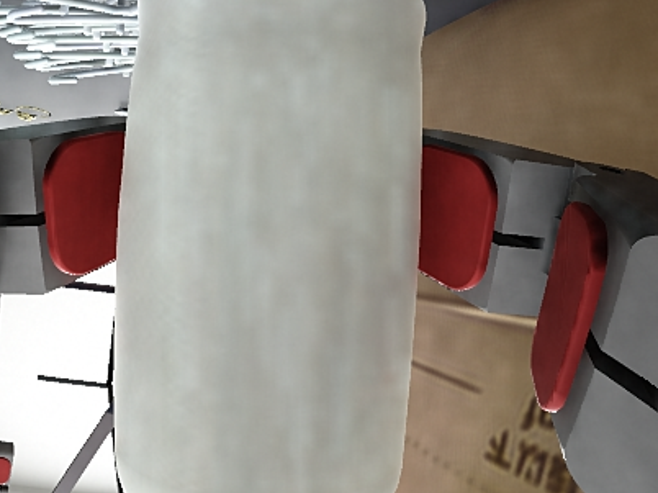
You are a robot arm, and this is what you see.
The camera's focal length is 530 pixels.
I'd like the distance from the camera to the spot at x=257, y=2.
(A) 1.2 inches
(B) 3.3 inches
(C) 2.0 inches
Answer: B
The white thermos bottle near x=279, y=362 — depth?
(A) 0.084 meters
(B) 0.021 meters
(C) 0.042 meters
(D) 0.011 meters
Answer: A
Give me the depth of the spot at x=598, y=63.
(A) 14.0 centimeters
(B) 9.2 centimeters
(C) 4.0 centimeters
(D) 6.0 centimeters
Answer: A
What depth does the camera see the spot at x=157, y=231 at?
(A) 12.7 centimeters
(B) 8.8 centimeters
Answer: B
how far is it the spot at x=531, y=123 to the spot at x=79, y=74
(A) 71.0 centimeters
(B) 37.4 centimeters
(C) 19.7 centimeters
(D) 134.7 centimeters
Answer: C
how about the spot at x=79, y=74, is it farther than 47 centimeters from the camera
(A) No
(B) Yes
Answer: A
